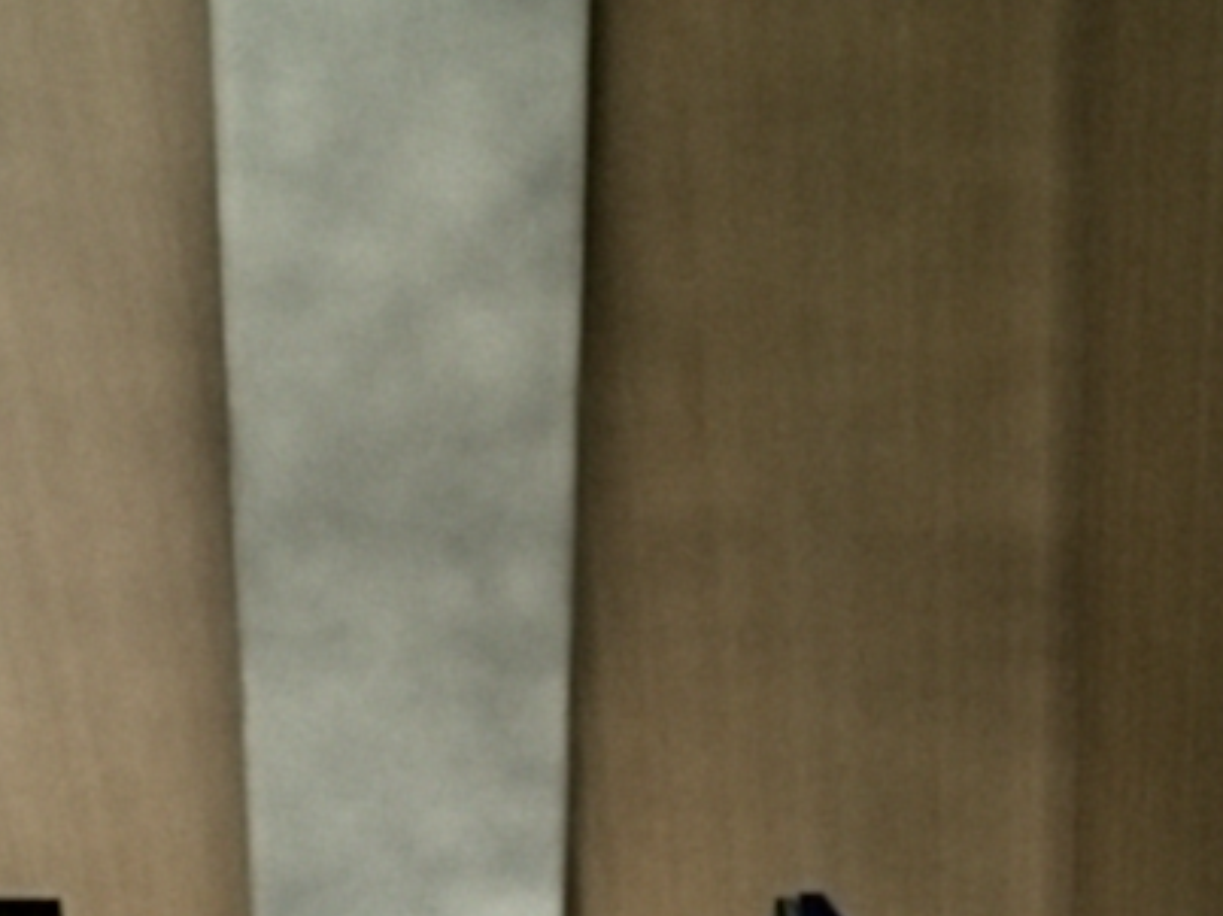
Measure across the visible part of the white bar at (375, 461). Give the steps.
Physical span ≈ 3.0 cm
Endpoints: (231, 461), (576, 461)
Span in pixels = 576 - 231 = 345 px
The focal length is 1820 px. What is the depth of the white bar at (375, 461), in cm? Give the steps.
Depth = focal length × physical span / span in pixels = 1820 × 3.0 / 345 = 15.8 cm
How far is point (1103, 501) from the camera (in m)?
0.166
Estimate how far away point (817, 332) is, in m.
0.165
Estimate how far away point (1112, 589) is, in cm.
16.6
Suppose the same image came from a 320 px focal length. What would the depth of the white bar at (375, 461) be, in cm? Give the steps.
Depth = focal length × physical span / span in pixels = 320 × 3.0 / 345 = 2.8 cm
